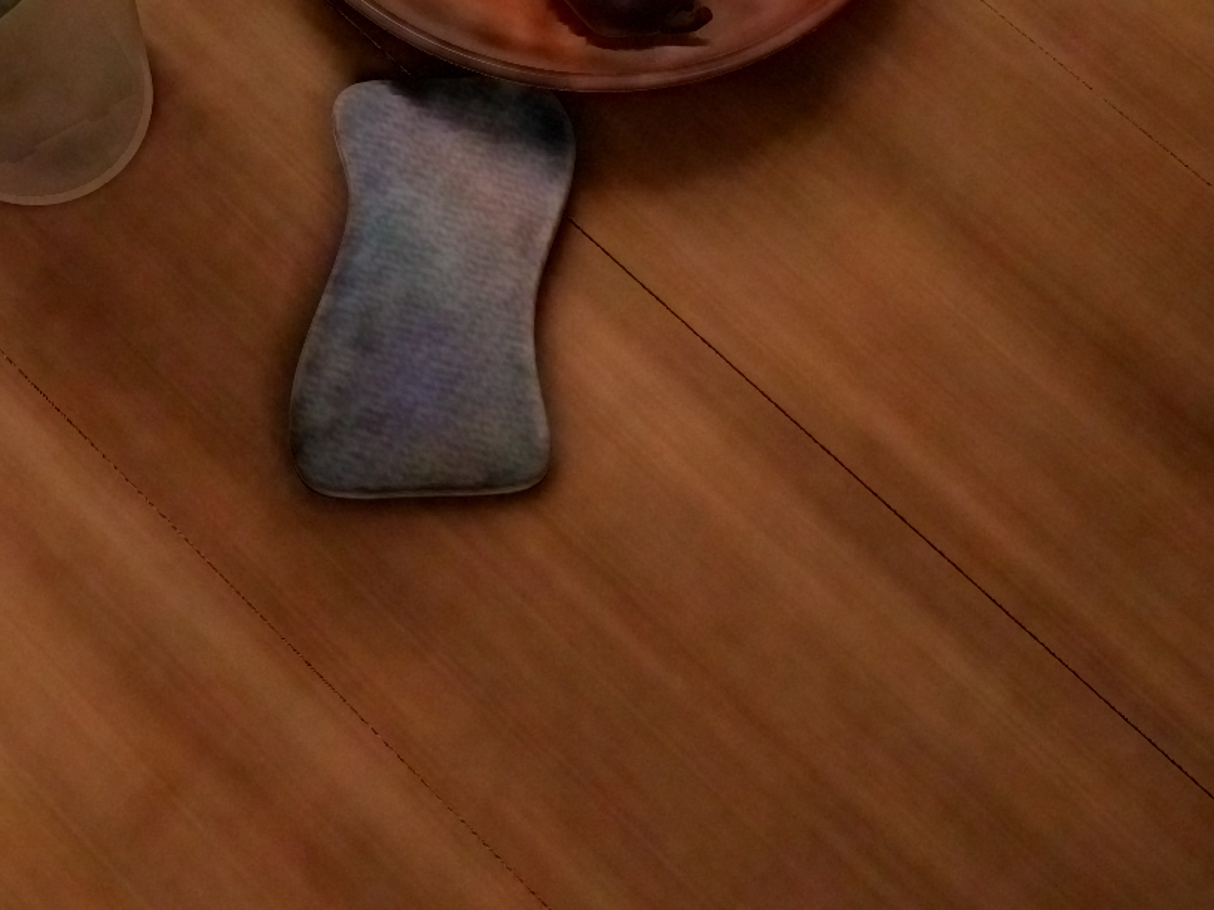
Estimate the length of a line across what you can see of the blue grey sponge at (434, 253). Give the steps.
True size ~ 12.3 cm
Edges: (415, 498), (448, 78)
Size in the image = sqrt((448 - 415)**2 + (498 - 78)**2) = 421 px
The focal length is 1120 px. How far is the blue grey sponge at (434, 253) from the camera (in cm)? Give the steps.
Depth = focal length * true size / size in the image = 1120 * 12.3 / 421 = 32.7 cm
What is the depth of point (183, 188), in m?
0.34
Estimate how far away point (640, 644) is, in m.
0.32
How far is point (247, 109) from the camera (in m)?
0.34
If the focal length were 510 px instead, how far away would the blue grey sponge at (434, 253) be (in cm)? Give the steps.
Depth = focal length * true size / size in the image = 510 * 12.3 / 421 = 14.9 cm
